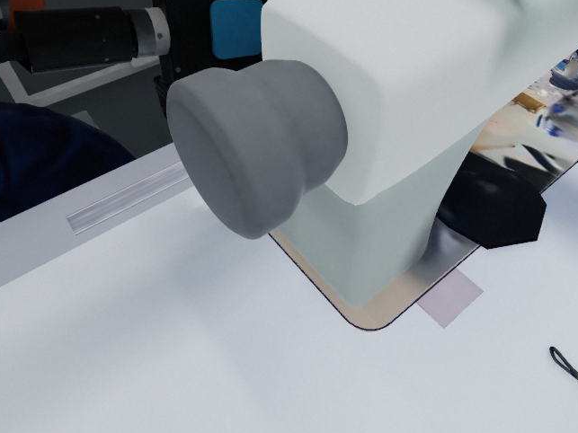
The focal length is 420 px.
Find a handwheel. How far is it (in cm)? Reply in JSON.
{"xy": [258, 128], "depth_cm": 18.8}
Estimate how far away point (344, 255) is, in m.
0.312
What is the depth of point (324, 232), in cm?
32.1
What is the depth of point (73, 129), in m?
0.776
